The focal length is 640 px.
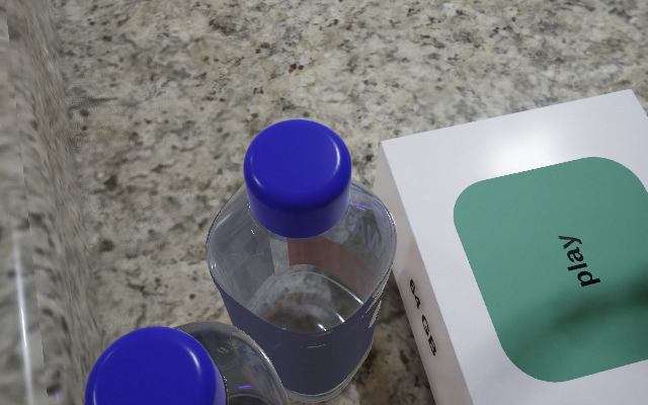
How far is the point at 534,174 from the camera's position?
305 millimetres

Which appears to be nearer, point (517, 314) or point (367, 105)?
point (517, 314)

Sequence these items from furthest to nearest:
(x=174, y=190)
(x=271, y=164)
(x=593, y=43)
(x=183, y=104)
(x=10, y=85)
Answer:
(x=593, y=43) → (x=183, y=104) → (x=174, y=190) → (x=10, y=85) → (x=271, y=164)

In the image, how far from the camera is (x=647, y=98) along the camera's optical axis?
41.0 centimetres

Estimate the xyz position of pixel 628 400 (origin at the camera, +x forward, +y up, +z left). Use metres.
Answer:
(0.255, -0.079, -0.122)

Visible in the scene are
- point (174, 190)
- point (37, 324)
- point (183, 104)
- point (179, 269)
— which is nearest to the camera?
point (37, 324)

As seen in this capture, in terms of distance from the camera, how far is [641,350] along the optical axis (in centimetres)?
26.5

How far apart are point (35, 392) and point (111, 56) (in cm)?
27.3

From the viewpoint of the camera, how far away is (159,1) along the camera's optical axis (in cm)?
44.8

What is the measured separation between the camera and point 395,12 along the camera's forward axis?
0.444 meters

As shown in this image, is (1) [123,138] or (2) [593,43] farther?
(2) [593,43]

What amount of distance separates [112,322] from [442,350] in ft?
0.570

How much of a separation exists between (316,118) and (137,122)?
11.2 centimetres

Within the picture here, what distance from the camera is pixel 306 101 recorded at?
0.407 metres

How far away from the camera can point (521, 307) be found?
0.273m

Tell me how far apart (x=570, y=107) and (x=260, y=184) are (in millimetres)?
212

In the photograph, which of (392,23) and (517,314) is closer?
(517,314)

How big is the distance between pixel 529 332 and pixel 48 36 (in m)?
0.335

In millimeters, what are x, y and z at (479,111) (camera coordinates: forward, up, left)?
(404, 57, -98)

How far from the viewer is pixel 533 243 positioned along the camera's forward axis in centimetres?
28.8

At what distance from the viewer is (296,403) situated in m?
0.319

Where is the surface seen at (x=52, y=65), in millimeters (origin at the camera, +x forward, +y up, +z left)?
(393, 85, 167)

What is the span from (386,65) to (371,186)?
0.093 meters
